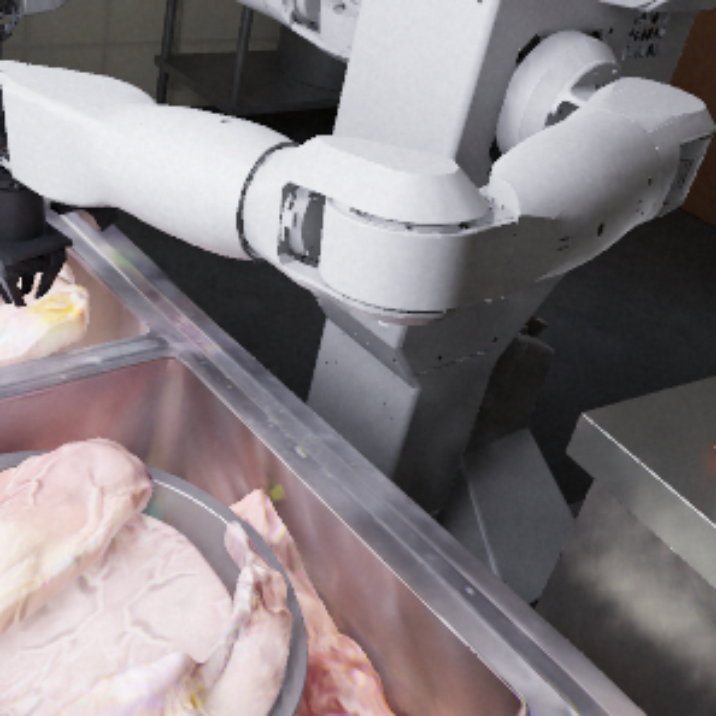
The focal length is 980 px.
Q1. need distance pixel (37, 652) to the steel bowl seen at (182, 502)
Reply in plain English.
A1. Straight line: 22 cm.

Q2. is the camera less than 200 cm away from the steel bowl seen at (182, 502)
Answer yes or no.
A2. yes

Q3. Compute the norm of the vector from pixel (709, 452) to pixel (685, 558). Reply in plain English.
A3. It's about 13 cm.

